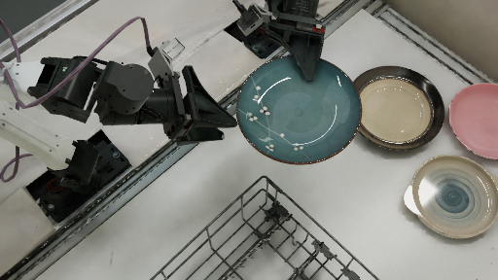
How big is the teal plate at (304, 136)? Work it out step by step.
Physical size ≈ 21.3 cm
Opposite edges: (236, 104), (361, 116)
Apparent size = √((361 - 236)² + (116 - 104)²) = 126 px
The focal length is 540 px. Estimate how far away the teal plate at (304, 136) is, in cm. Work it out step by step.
Depth = focal length × physical size / apparent size = 540 × 21.3 / 126 = 91.3 cm
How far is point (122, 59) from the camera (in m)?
1.335
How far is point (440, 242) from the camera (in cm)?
112.2
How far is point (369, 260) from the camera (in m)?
1.108
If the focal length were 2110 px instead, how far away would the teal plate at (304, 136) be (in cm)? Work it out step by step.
Depth = focal length × physical size / apparent size = 2110 × 21.3 / 126 = 356.7 cm
